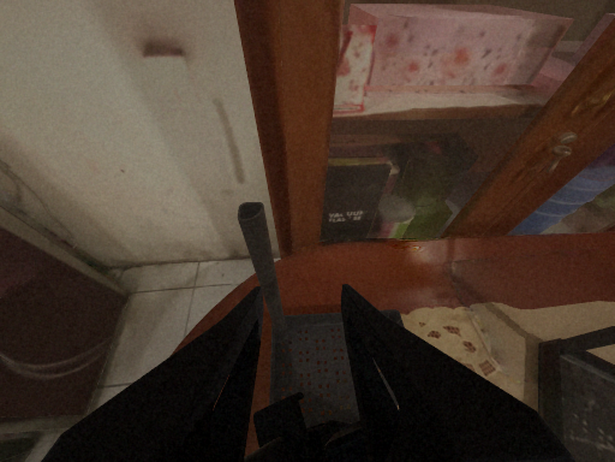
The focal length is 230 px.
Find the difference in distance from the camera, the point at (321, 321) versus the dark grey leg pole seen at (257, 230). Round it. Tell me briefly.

The point at (321, 321) is 18 cm farther back.

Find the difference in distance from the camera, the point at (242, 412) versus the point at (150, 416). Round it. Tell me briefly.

The point at (242, 412) is 4 cm farther back.

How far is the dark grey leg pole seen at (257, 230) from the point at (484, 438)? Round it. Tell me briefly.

Around 11 cm.

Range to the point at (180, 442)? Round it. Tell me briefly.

That's 4 cm.

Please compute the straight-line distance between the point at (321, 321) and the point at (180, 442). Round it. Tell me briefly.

Approximately 29 cm.

